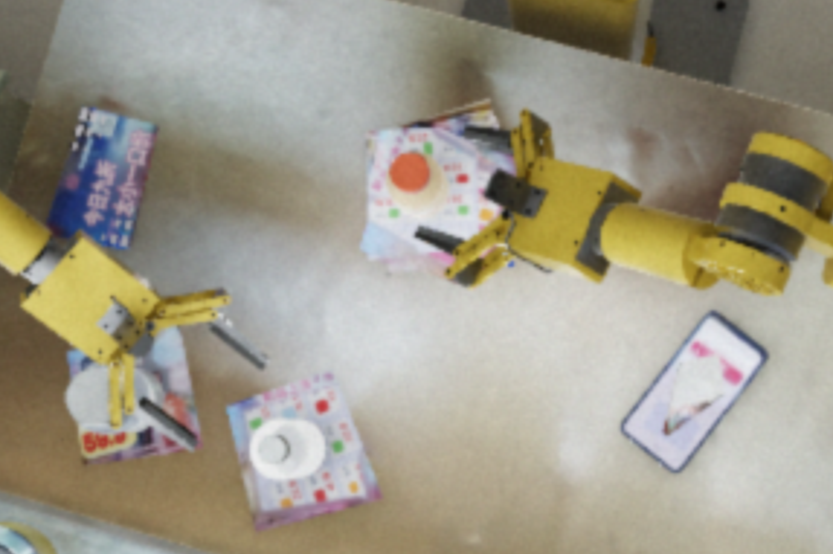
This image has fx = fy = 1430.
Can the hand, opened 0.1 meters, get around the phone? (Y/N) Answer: Y
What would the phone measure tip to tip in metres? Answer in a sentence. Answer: I'd put the phone at 0.16 meters.
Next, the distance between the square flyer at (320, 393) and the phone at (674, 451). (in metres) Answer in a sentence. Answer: That's roughly 0.38 meters.
